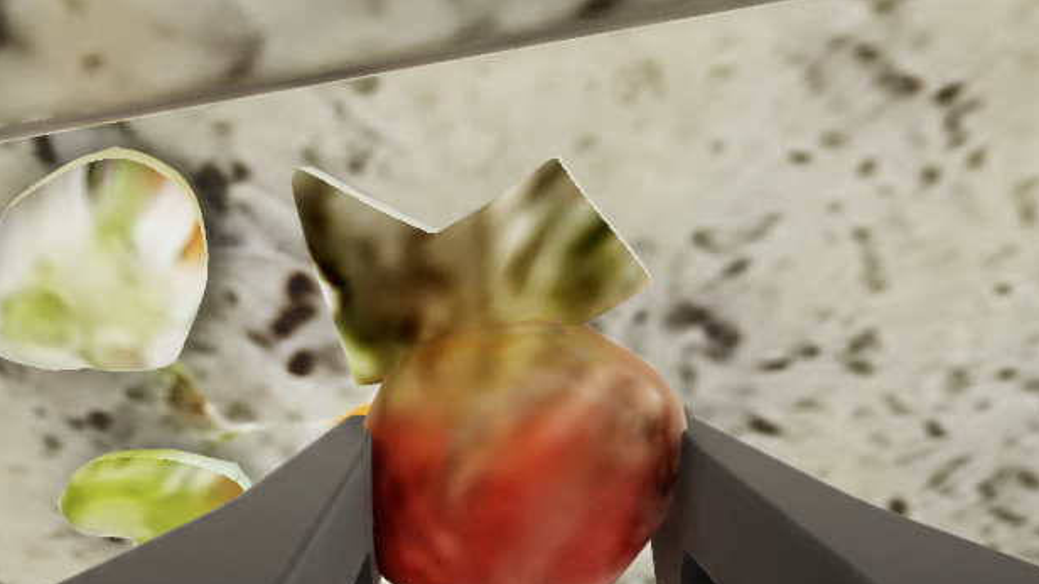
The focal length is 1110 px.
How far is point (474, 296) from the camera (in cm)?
9.4
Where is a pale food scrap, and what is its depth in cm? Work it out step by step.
Location: (129, 294)
Edge pixels: (65, 164), (65, 369)
Span in pixels = 369 - 164 = 205 px
Actual span ≈ 2.8 cm
Distance = focal length * actual span / span in pixels = 1110 * 2.8 / 205 = 15.2 cm
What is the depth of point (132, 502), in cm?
16.7
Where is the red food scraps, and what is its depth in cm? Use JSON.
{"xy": [476, 313], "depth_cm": 9.4}
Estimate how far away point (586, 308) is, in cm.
9.4
